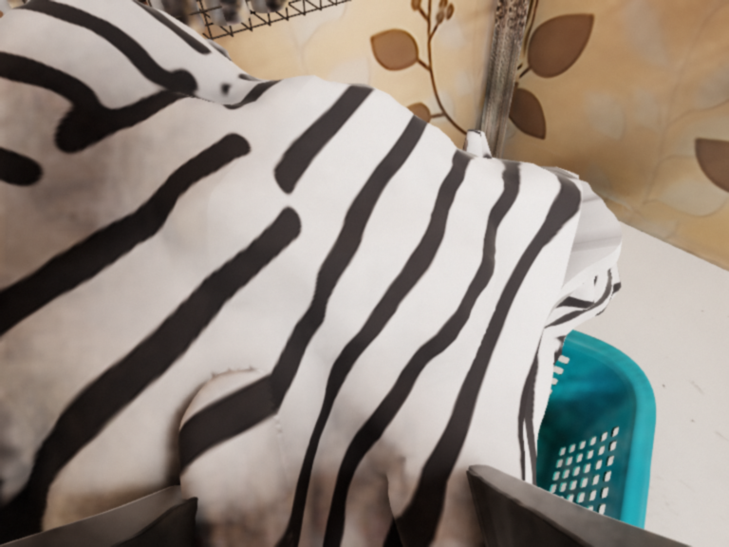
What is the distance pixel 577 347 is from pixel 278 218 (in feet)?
0.907

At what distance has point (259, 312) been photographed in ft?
0.265

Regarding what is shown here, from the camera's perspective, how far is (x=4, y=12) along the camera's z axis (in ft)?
0.456

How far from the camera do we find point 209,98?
10.2cm

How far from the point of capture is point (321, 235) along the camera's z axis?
8.2cm

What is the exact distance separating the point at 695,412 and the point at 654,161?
32.5 cm

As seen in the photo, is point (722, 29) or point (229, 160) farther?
point (722, 29)

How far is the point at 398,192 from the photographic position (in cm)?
10.1

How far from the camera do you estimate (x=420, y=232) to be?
0.094 metres

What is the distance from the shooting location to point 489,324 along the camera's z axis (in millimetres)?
113

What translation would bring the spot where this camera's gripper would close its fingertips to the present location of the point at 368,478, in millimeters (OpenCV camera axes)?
(3, -6, -2)

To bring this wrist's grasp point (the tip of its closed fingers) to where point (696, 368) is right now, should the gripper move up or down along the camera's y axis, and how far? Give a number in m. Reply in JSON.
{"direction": "down", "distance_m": 0.045}

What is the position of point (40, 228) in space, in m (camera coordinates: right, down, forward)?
(-0.056, -0.008, 0.068)

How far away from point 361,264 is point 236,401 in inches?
1.44

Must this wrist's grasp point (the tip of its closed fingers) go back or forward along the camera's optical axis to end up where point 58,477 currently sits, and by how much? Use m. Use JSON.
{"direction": "back", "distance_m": 0.018}

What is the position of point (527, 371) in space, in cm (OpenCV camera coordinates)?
(4.7, 2.9, 11.4)

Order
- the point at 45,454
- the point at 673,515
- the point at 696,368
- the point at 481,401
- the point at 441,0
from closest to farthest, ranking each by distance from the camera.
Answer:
the point at 45,454 → the point at 481,401 → the point at 673,515 → the point at 696,368 → the point at 441,0

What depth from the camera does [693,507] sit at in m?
0.303

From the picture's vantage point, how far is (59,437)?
66 mm

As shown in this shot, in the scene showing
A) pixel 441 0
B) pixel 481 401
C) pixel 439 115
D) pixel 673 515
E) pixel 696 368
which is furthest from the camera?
pixel 439 115

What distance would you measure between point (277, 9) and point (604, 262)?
0.593 feet

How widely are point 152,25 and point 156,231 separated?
49mm

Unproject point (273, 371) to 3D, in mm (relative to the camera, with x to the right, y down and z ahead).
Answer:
(-18, 19, 77)

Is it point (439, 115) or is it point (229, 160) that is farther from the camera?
point (439, 115)

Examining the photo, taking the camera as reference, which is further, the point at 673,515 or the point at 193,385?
the point at 673,515

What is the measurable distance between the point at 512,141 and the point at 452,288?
64.8 cm

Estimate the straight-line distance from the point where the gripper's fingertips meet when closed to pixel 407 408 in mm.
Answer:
21
